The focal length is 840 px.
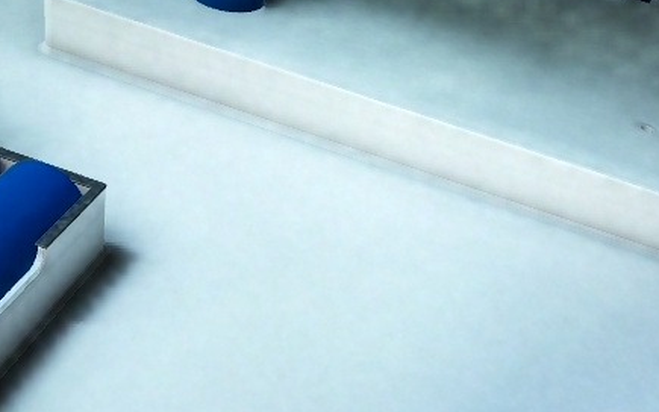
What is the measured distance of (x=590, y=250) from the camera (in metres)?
0.161

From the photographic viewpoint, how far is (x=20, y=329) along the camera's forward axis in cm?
11.7

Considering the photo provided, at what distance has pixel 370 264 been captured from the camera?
0.146 m

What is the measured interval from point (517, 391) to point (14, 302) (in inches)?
2.89

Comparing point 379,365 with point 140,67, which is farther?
point 140,67

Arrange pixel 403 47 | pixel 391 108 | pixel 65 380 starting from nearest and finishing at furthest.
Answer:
1. pixel 65 380
2. pixel 391 108
3. pixel 403 47

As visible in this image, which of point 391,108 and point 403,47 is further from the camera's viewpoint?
point 403,47

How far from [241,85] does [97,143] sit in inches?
1.21

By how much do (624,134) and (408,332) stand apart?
0.071 metres

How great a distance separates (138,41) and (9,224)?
66 mm

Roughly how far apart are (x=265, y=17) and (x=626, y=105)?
8.2 centimetres

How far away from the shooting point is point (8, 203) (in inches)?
4.68

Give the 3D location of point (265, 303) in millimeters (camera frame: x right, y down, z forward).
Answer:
(-10, 15, 133)

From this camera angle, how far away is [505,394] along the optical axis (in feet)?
0.418

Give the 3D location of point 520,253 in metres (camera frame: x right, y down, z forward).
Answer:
(0.036, 0.009, 0.156)

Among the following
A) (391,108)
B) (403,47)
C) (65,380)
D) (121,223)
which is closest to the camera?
(65,380)

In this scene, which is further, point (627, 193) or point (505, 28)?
point (505, 28)

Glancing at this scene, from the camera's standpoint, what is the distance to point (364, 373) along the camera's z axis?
126 mm

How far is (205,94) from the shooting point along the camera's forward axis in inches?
6.87

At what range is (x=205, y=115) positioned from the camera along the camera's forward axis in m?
0.173

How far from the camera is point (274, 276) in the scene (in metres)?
0.139

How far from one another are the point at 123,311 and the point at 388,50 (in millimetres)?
85

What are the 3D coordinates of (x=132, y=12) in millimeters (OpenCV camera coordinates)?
(-40, -39, 172)
